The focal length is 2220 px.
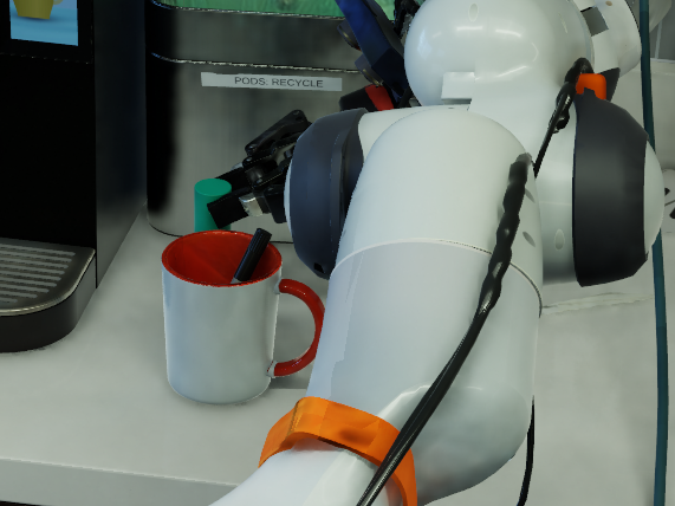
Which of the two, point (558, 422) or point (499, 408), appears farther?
point (558, 422)

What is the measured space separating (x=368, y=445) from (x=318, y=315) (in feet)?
2.034

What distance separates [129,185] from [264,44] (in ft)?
0.597

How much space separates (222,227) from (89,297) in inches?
5.97

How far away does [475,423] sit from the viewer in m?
1.080

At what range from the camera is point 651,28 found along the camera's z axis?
1.989 meters

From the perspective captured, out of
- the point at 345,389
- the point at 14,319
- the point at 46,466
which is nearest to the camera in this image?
the point at 345,389

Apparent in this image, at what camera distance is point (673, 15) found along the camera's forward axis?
203.5 cm

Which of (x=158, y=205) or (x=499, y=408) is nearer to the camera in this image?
(x=499, y=408)

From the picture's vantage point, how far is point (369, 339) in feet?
3.576

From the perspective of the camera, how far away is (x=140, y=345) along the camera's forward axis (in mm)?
1766

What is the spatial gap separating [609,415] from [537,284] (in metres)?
0.579

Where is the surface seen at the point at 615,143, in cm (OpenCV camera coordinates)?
(15.5, -6.1, 123.6)

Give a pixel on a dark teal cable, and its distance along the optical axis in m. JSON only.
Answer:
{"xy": [660, 307], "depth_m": 1.687}

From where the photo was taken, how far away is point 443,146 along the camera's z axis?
1.153 meters

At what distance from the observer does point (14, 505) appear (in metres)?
1.649

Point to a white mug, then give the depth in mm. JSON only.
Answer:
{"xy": [199, 332], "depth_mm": 1658}

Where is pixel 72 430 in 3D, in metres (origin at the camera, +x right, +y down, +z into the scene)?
(-0.197, 0.132, 1.656)

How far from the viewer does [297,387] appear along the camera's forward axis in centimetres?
172.0
